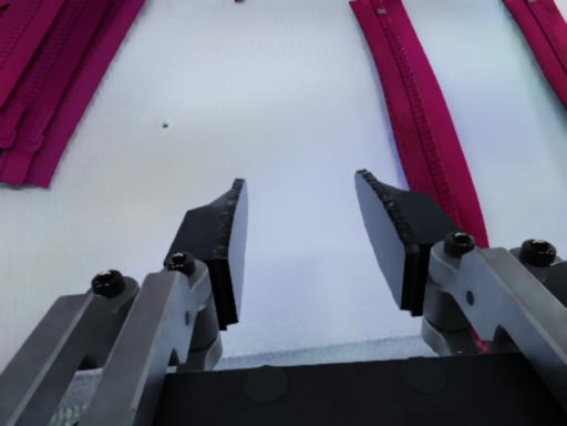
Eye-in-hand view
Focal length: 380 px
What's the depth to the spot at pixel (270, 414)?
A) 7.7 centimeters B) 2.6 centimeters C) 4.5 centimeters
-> C
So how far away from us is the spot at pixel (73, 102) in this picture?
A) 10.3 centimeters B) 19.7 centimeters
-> B
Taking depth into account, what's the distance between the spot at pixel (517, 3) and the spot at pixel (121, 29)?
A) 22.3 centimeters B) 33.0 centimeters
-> A
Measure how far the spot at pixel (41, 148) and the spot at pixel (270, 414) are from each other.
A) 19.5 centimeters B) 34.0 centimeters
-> A
